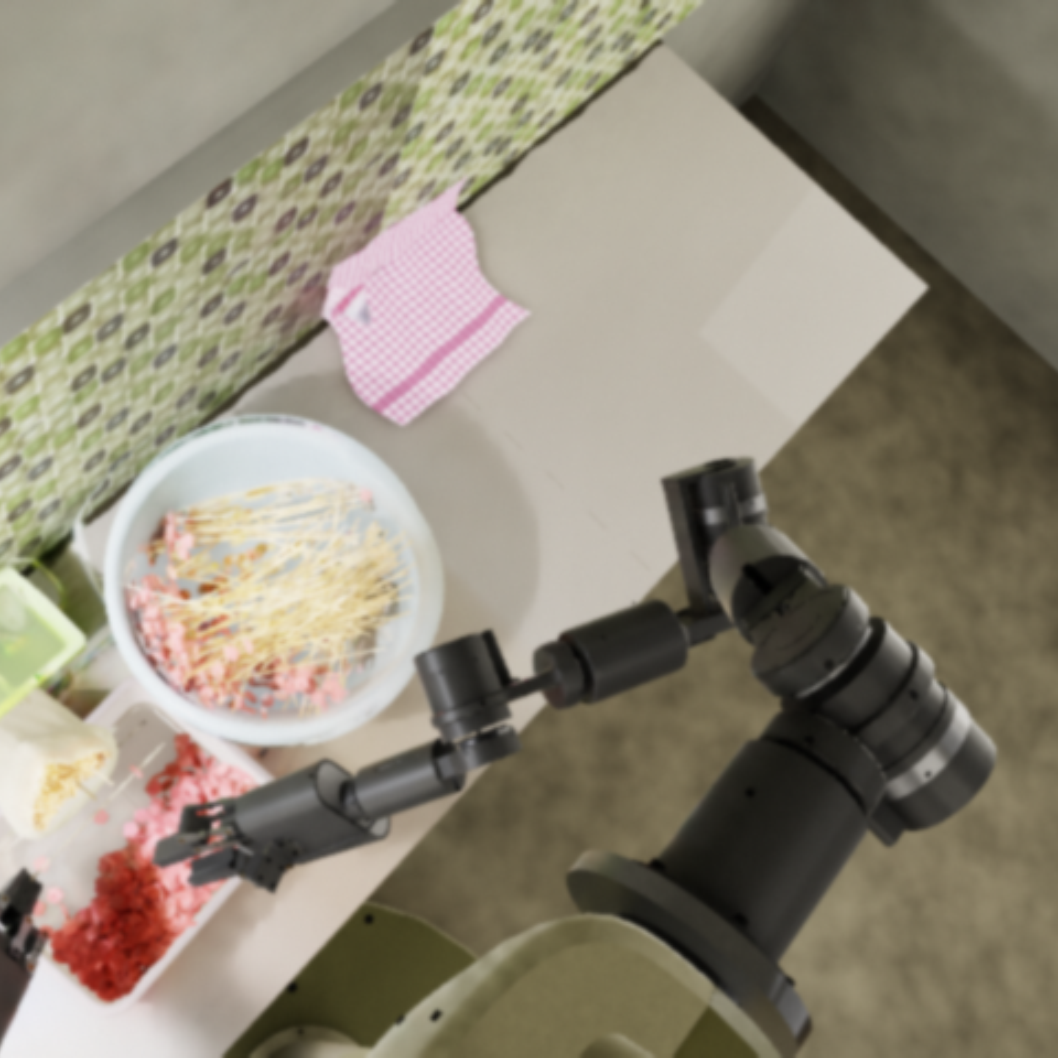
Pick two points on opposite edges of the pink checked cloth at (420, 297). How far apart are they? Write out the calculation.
True span ~ 19.6 cm
Endpoints: (377, 237), (470, 367)
Apparent span = sqrt((470 - 377)**2 + (367 - 237)**2) = 160 px
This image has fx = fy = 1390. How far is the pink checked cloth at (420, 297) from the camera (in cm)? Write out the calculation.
Distance from the camera = focal length * true span / apparent span = 1390 * 19.6 / 160 = 170.3 cm
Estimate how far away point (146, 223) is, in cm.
112.5
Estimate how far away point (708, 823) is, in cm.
83.3
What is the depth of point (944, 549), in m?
2.686
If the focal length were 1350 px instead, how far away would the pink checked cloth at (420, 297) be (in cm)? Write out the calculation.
Distance from the camera = focal length * true span / apparent span = 1350 * 19.6 / 160 = 165.4 cm
